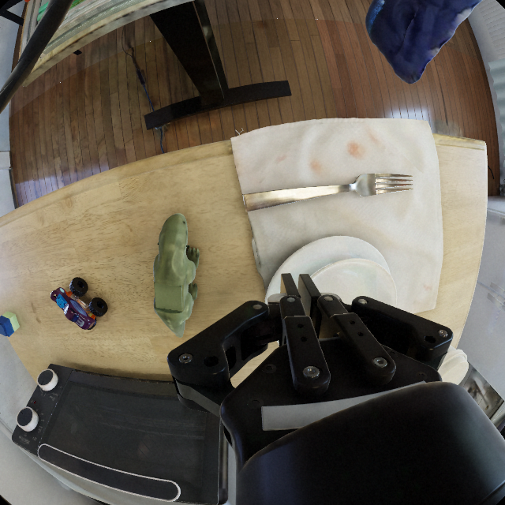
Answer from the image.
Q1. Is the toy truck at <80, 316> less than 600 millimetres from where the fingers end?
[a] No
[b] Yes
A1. b

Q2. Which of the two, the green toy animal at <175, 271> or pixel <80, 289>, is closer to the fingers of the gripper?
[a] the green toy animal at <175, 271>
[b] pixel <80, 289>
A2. a

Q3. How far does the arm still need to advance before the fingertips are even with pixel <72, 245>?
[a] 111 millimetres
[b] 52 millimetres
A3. a

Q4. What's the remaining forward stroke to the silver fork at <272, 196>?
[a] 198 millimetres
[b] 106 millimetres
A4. b

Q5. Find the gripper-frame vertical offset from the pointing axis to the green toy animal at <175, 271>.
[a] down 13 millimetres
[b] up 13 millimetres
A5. a

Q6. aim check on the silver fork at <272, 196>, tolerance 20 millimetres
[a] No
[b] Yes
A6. a

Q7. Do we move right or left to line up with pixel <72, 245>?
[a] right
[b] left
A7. b

